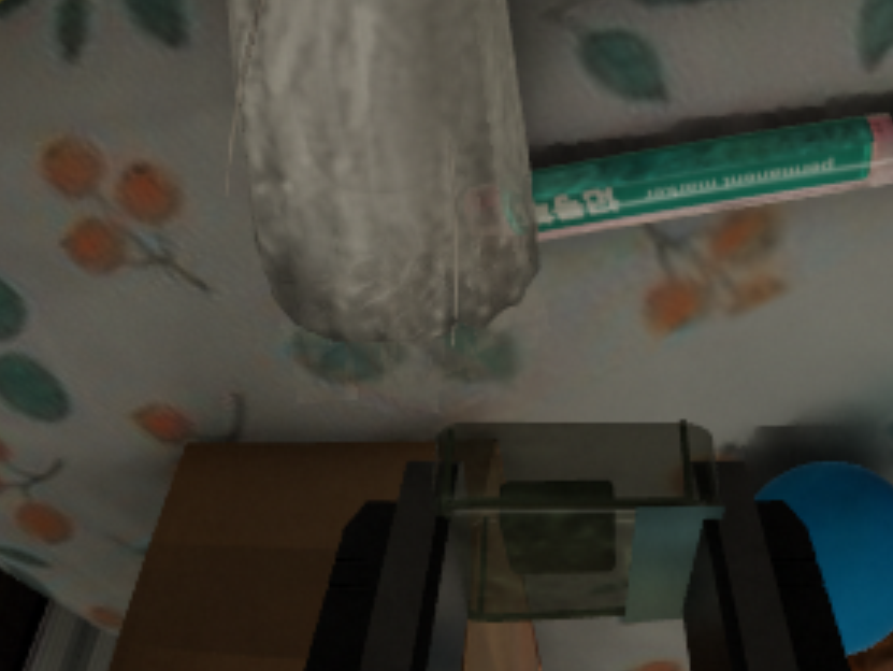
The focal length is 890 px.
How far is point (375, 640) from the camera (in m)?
0.084
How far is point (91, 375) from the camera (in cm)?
26.7
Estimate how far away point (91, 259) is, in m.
0.233
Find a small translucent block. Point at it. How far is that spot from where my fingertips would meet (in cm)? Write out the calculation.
Where the fingertips would meet: at (575, 547), depth ≈ 11.2 cm
Small translucent block: at (504, 491), depth ≈ 9.9 cm
Forward = object depth − fingertip depth = 9.9 − 11.2 = -1.3 cm
Right of the fingertips ≈ -0.8 cm
Down from the fingertips ≈ -0.9 cm
Total distance = √(forward² + right² + down²) = √((-1.3)² + (-0.8)² + (-0.9)²) = 1.8 cm
